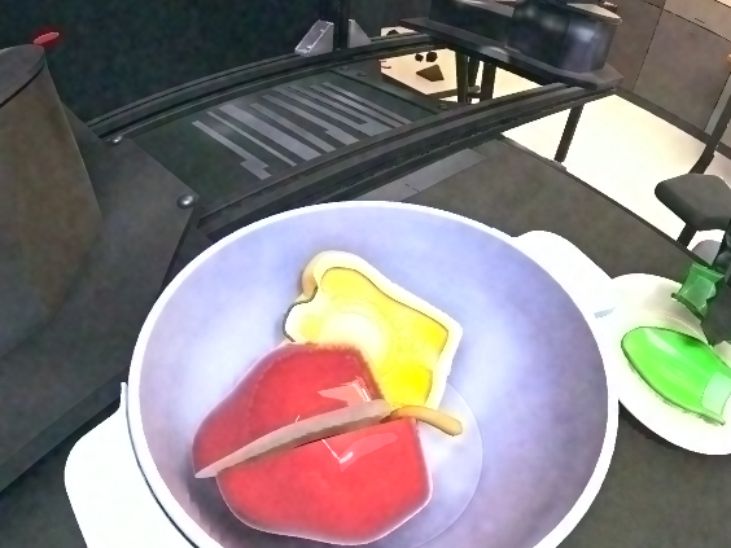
1. which one is more distant the spot at pixel <206, 26> or the green toy vegetable at pixel <697, 388>
[1] the spot at pixel <206, 26> [2] the green toy vegetable at pixel <697, 388>
[1] the spot at pixel <206, 26>
2. So how far away from us is the red toy food at pixel <362, 492> in this picture?
[1] 22.5 cm [2] 14.1 cm [3] 8.9 cm
[3] 8.9 cm
3. Of the two, the spot at pixel <358, 272> and the spot at pixel <267, 546>, which one is farther back?
[1] the spot at pixel <358, 272> [2] the spot at pixel <267, 546>
[1] the spot at pixel <358, 272>
4. Could you estimate how far the spot at pixel <118, 342> is from the camera?
[1] 21.1 cm [2] 13.2 cm
[2] 13.2 cm
5. is the spot at pixel <467, 134> closer than 10 cm to the camera
[1] Yes [2] No
[2] No
